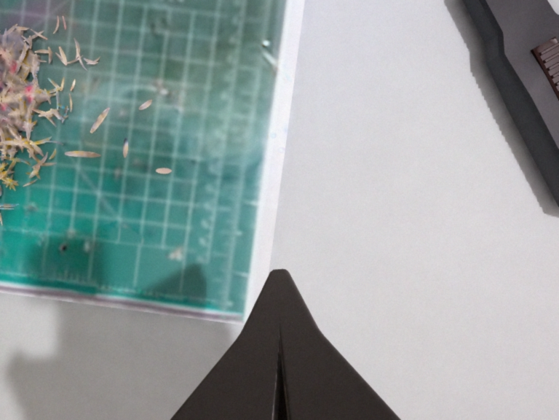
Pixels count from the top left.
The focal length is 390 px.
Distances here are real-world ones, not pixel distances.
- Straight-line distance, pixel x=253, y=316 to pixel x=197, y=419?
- Around 2.9 cm
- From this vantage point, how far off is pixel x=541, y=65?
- Around 18.4 cm
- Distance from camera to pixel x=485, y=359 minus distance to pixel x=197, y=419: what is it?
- Around 15.9 cm
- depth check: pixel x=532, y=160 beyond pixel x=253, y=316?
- Yes
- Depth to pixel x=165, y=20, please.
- Around 20.3 cm
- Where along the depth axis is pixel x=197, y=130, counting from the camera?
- Around 20.5 cm
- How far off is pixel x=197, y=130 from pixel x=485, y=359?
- Around 19.7 cm
